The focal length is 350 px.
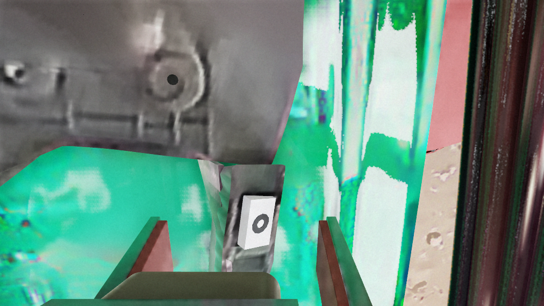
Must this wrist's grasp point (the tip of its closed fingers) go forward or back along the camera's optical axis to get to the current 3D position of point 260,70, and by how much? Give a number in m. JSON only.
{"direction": "back", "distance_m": 0.025}

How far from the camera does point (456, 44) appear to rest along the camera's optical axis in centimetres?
65.9

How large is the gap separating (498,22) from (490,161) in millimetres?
54

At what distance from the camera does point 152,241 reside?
118 mm

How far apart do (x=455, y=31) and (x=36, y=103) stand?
2.330ft

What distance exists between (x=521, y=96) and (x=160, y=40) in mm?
123

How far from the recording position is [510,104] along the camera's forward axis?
0.131m

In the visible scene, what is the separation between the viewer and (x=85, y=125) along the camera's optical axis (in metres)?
0.114

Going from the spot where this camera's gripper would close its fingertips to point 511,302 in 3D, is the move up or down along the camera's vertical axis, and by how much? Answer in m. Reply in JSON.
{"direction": "down", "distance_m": 0.029}

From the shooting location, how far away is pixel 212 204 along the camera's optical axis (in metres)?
0.133

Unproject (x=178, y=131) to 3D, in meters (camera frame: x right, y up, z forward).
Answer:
(-0.031, 0.007, 0.117)

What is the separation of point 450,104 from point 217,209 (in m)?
0.695

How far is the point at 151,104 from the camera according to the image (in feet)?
0.368

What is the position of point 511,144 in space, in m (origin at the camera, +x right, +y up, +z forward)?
(0.092, 0.003, 0.137)

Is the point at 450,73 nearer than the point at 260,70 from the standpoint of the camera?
No

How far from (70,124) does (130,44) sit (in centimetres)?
3.4

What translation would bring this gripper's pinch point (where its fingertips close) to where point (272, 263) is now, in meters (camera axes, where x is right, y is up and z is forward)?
(0.011, -0.009, 0.007)

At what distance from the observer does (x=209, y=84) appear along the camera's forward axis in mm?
110

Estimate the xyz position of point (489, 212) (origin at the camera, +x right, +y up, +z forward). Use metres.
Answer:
(0.093, -0.025, 0.152)

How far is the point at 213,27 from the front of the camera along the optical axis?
102 mm

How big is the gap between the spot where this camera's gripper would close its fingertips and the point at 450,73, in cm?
67.5

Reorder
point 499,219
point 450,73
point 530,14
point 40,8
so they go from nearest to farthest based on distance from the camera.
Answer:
point 40,8
point 530,14
point 499,219
point 450,73

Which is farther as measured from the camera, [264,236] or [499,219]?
[499,219]

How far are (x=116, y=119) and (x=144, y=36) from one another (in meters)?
0.029

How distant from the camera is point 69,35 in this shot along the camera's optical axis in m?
0.099

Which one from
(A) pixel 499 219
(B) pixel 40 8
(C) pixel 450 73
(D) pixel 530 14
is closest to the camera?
(B) pixel 40 8

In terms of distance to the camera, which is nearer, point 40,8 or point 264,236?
point 40,8
